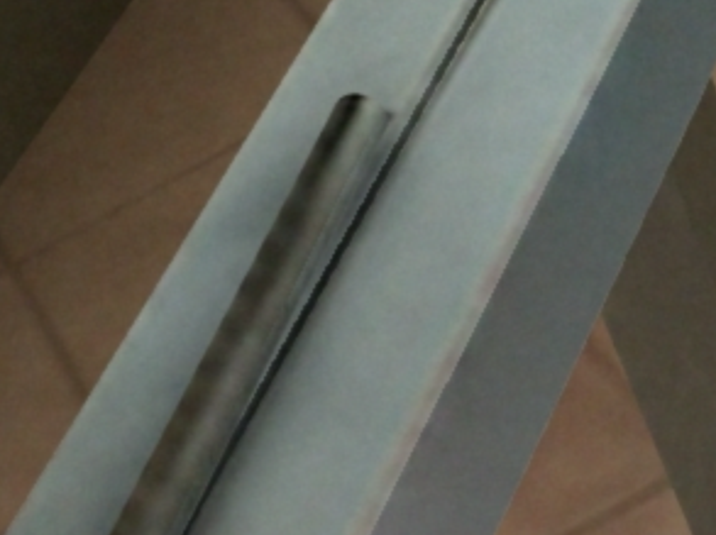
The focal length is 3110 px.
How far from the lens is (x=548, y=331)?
0.513 m

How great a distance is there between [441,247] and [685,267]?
134mm

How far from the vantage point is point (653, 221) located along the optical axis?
627mm

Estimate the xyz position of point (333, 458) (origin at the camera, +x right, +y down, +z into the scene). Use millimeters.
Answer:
(-4, 29, 476)

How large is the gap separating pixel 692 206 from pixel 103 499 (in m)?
0.179

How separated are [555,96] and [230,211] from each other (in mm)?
60

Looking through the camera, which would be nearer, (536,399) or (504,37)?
(536,399)

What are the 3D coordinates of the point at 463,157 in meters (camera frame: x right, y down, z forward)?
(0.018, -0.019, 0.528)

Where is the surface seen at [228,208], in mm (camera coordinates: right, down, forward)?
(-22, -10, 541)

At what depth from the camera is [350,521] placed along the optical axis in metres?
0.463

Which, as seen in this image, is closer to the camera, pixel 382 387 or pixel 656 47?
pixel 382 387

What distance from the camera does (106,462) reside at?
0.496m

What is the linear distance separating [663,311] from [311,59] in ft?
0.370

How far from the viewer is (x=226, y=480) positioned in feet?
1.579

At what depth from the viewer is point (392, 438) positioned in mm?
475

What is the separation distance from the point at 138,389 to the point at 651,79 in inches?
4.38

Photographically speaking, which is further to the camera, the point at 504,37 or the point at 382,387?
the point at 504,37

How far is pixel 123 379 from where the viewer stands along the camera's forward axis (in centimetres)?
51.2

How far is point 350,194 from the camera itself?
523 millimetres

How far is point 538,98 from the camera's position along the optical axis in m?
0.533
